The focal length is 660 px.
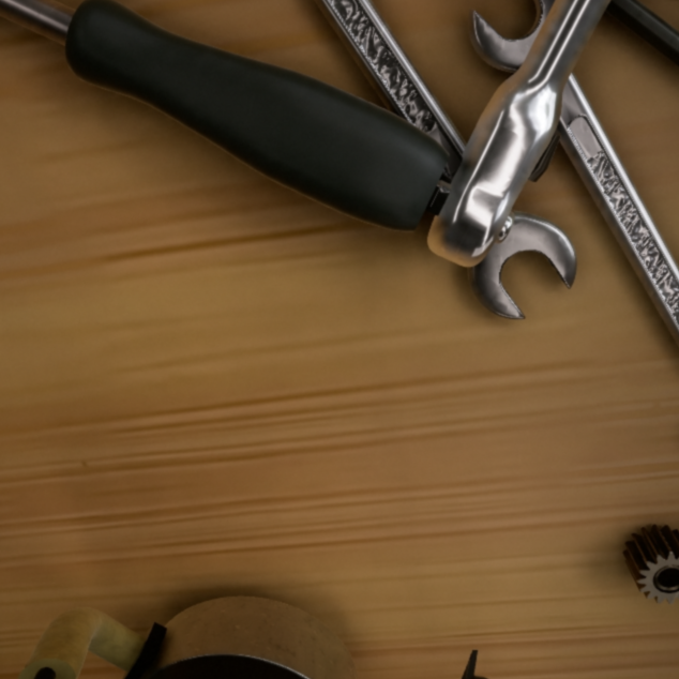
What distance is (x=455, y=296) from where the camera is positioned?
176mm

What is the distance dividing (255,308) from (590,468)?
0.107 m

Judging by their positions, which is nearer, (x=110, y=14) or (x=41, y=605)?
(x=110, y=14)

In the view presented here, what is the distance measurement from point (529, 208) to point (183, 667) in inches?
6.10

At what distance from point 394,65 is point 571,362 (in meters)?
0.090

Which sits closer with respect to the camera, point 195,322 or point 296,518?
point 195,322

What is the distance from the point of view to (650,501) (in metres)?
0.194

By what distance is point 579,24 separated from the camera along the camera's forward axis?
0.420ft

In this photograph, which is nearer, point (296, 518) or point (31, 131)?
point (31, 131)

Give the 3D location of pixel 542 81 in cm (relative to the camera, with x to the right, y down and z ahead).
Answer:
(4.1, -5.2, 13.3)

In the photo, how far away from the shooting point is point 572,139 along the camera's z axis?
0.155 meters

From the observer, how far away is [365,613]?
21.7cm

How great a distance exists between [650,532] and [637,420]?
3.8cm

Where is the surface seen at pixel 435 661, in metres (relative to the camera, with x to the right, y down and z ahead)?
(0.032, 0.108, 0.223)

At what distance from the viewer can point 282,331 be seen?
184 millimetres

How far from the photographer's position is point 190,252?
17.7 cm

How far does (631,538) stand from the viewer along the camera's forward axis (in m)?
0.199
